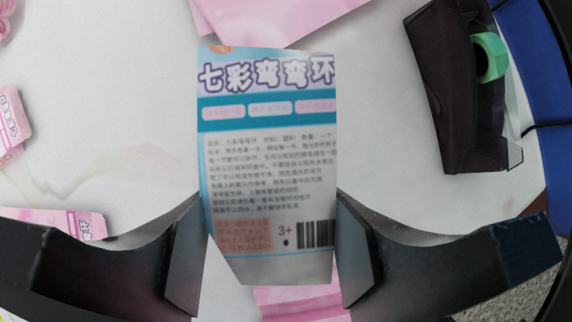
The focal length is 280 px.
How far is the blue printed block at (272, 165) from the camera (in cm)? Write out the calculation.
Real size ≈ 6.5 cm
Edges: (198, 165), (336, 165)
Size in the image = 336 - 198 = 138 px
Distance from the camera = focal length · real size / size in the image = 280 · 6.5 / 138 = 13.2 cm
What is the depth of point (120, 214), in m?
0.24
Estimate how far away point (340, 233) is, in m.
0.12
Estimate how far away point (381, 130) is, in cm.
22.7
